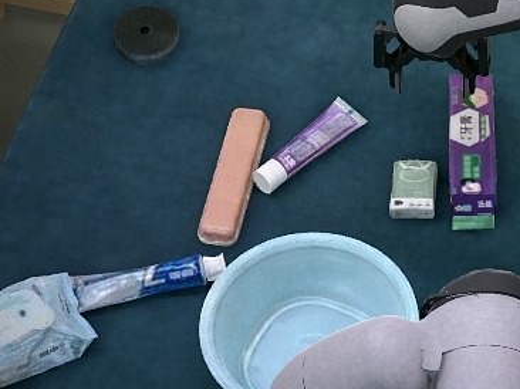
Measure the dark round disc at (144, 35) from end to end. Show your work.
True span ≈ 8.4 cm
Edge pixels: (113, 35), (178, 35)
Apparent span = 178 - 113 = 65 px
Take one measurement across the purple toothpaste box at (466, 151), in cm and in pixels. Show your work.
True span ≈ 5.8 cm
Edge pixels: (448, 151), (495, 151)
Apparent span = 495 - 448 = 47 px
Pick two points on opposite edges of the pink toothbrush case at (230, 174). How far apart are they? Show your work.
True span ≈ 4.6 cm
Edge pixels: (216, 170), (251, 180)
Apparent span = √((251 - 216)² + (180 - 170)²) = 36 px
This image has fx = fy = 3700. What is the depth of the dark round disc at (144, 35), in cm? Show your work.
Depth = focal length · true span / apparent span = 3700 · 8.4 / 65 = 478.2 cm
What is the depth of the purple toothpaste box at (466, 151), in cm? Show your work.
Depth = focal length · true span / apparent span = 3700 · 5.8 / 47 = 456.6 cm
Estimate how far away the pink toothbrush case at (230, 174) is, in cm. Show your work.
Depth = focal length · true span / apparent span = 3700 · 4.6 / 36 = 472.8 cm
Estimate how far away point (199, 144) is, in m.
4.69
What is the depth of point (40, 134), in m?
4.71
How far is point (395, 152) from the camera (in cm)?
466.7
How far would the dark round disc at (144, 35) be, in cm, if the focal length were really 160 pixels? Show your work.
Depth = focal length · true span / apparent span = 160 · 8.4 / 65 = 20.7 cm
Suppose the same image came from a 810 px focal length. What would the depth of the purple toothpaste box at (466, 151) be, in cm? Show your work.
Depth = focal length · true span / apparent span = 810 · 5.8 / 47 = 100.0 cm
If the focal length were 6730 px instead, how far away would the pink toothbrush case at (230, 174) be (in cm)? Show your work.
Depth = focal length · true span / apparent span = 6730 · 4.6 / 36 = 859.9 cm
